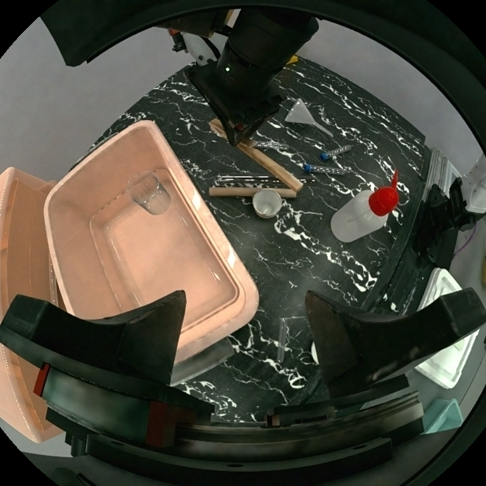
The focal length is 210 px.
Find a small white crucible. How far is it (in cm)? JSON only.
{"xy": [266, 199], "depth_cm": 35.0}
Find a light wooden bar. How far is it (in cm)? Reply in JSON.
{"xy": [264, 162], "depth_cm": 25.8}
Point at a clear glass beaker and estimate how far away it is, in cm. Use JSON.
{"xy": [150, 190], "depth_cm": 34.7}
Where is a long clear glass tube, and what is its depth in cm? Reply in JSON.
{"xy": [253, 178], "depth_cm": 35.1}
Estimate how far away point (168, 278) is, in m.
0.331
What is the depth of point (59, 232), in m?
0.223
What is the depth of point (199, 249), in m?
0.342
